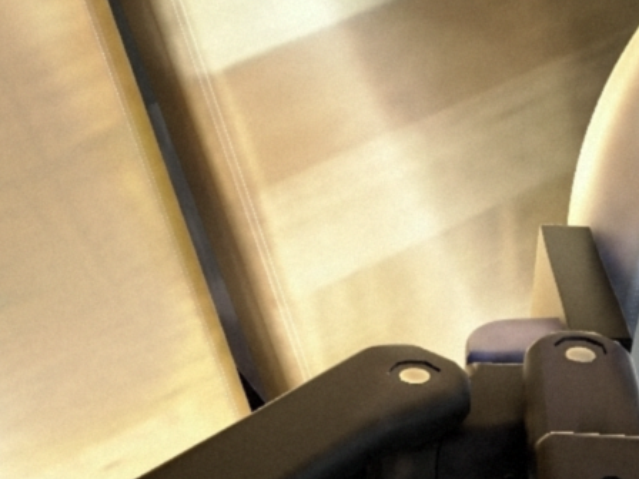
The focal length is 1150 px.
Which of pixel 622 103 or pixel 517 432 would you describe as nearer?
pixel 517 432

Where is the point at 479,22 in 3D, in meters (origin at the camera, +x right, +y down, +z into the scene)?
(0.033, -0.044, 0.234)

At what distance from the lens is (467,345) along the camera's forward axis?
0.453 ft

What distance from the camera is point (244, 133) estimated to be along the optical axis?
0.221 metres

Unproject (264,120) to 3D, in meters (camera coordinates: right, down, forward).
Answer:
(-0.010, -0.023, 0.222)

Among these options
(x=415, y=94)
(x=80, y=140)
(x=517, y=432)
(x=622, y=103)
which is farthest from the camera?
(x=415, y=94)

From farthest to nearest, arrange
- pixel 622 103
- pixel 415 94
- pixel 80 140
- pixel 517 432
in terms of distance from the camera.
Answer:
pixel 415 94 → pixel 80 140 → pixel 622 103 → pixel 517 432

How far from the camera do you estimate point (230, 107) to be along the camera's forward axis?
218 millimetres

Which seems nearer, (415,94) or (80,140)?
(80,140)

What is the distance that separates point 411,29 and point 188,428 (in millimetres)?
93

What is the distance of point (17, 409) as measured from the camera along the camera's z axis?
0.725ft

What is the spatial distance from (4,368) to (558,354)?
127 millimetres

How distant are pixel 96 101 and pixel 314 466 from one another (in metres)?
0.118

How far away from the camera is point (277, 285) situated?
0.236 meters

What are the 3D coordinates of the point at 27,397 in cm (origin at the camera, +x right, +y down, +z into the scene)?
(-5.5, 3.0, 22.1)

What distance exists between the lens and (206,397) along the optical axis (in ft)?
0.779

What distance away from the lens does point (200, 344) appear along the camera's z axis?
232 millimetres

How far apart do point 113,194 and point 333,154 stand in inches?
1.76

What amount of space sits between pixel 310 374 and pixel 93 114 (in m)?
0.075

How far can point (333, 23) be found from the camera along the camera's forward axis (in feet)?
0.724

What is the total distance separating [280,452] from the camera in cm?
10.6
